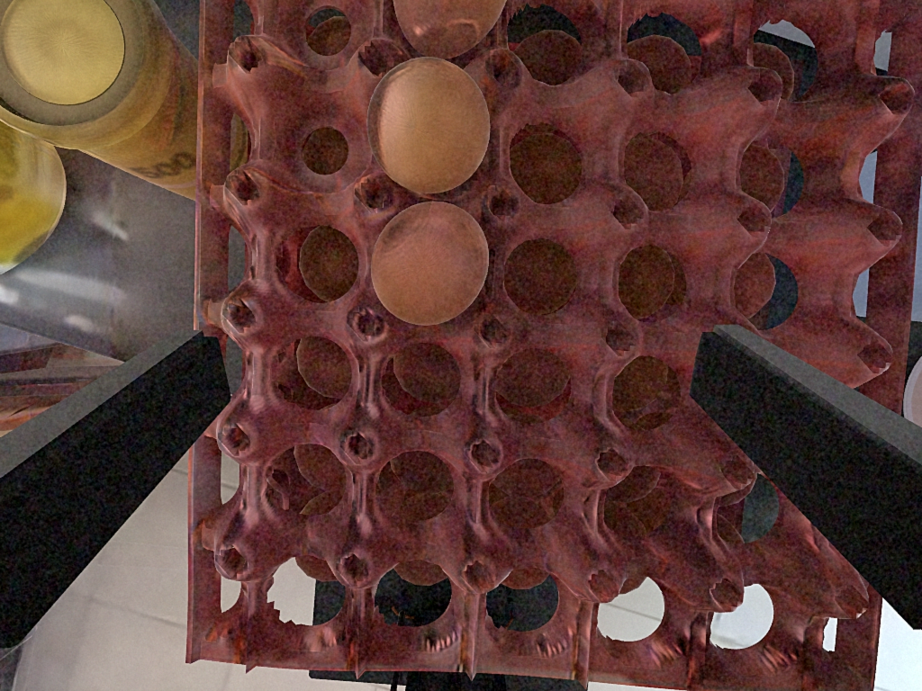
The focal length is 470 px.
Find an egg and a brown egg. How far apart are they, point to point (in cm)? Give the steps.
Egg: pixel (441, 125), depth ≈ 14.9 cm
Brown egg: pixel (417, 273), depth ≈ 15.1 cm
Gap across the image ≈ 4.7 cm
Depth gap = 15.1 - 14.9 = 0.2 cm
Total distance = sqrt(gap across the image^2 + depth gap^2) = sqrt(4.7^2 + 0.2^2) = 4.7 cm
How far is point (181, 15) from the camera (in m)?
0.312
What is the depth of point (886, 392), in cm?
19.4
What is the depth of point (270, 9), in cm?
18.4
